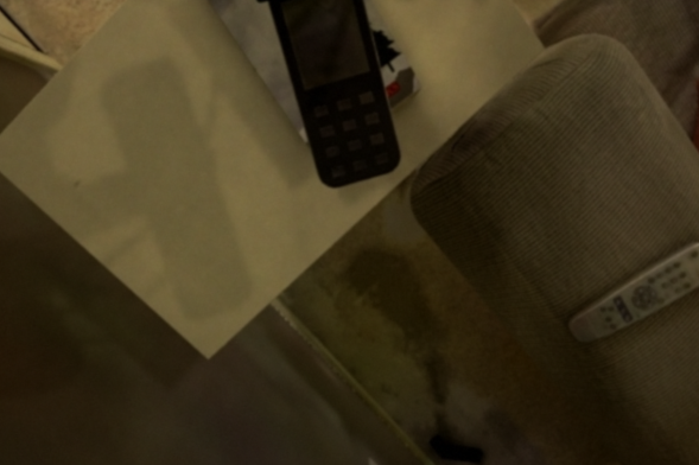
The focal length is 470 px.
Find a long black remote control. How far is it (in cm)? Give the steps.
Position in the image: (324, 43)
Opposite edges: (289, 77), (377, 55)
Size in the image = sqrt((377 - 289)^2 + (77 - 55)^2) = 91 px
True size ≈ 5.3 cm
Depth = focal length * true size / size in the image = 470 * 5.3 / 91 = 27.4 cm
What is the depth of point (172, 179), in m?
0.419
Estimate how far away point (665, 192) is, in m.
0.523
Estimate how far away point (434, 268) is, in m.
1.224
